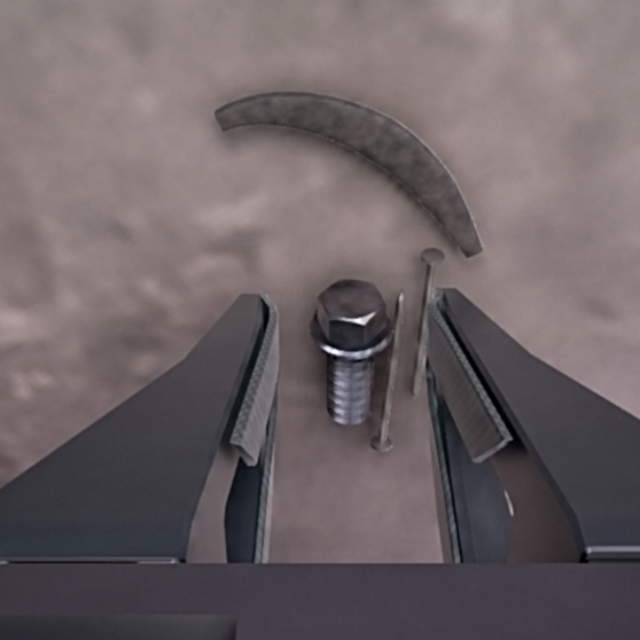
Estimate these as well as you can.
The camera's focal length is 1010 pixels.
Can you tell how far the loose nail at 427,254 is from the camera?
17.2 cm
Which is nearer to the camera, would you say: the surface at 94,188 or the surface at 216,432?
the surface at 216,432
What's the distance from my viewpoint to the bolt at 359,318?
16.6 cm
